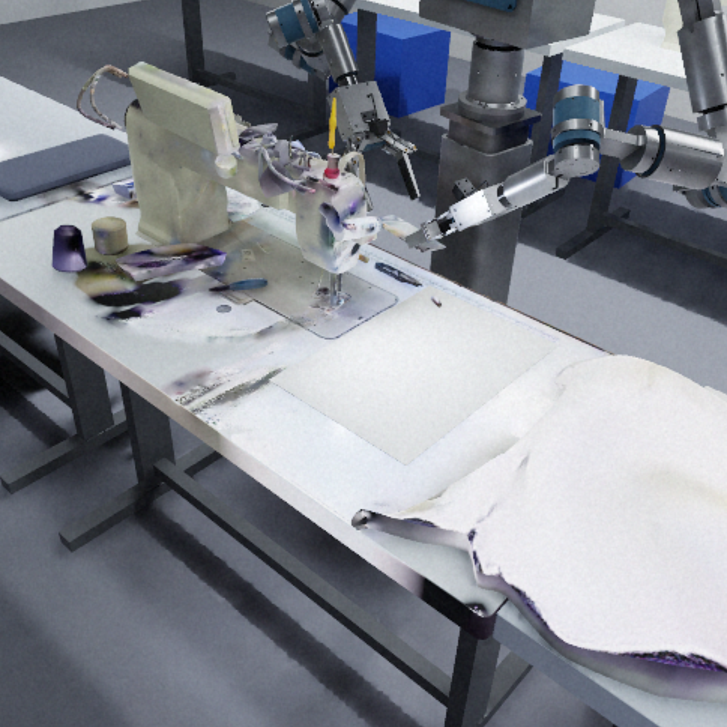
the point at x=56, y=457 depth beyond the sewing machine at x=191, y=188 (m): 0.62
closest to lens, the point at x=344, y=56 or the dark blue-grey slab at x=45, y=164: point at x=344, y=56
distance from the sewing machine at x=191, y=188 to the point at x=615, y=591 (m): 1.00
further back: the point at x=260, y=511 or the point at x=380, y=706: point at x=260, y=511
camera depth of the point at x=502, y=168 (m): 1.61
